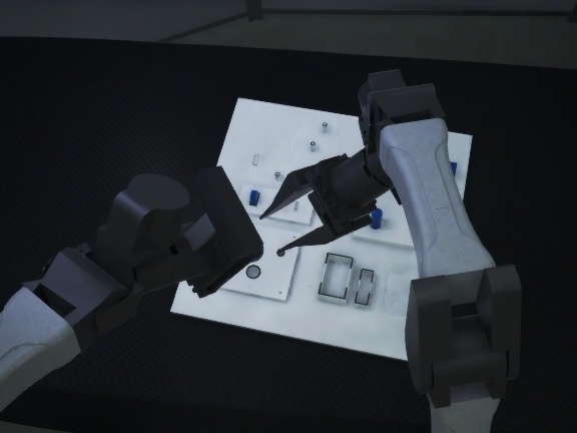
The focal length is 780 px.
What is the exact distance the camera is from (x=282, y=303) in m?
1.12

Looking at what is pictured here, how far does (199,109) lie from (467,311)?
53.9 cm

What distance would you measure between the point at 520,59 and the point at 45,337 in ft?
6.18

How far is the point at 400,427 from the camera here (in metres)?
1.05

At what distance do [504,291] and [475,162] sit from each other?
592 mm

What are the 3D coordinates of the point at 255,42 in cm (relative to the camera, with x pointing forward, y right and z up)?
(231.0, -9.6, 51.5)

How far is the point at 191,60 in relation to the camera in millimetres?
1339

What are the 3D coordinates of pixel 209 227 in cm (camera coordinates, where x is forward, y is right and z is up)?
(76.5, -7.7, -1.0)

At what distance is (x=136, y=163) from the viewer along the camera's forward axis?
1.25 meters

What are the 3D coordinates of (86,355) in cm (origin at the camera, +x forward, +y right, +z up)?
(110.0, -28.5, -19.6)

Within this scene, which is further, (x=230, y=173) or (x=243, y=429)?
(x=230, y=173)

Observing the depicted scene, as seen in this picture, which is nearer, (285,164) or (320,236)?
(320,236)

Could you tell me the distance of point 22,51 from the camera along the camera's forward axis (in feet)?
4.48

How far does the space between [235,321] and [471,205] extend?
0.40 meters

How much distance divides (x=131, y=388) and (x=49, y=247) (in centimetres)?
26.1

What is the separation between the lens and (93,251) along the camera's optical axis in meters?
0.74

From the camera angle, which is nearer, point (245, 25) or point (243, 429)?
point (243, 429)

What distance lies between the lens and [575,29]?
7.474ft

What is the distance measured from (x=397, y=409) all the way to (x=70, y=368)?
456mm

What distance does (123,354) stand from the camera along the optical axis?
1.10 metres

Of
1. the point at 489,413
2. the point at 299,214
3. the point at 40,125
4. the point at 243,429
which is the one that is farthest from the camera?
the point at 40,125

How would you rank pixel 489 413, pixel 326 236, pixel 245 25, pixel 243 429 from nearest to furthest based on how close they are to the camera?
pixel 489 413
pixel 326 236
pixel 243 429
pixel 245 25

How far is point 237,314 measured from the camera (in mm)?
1111
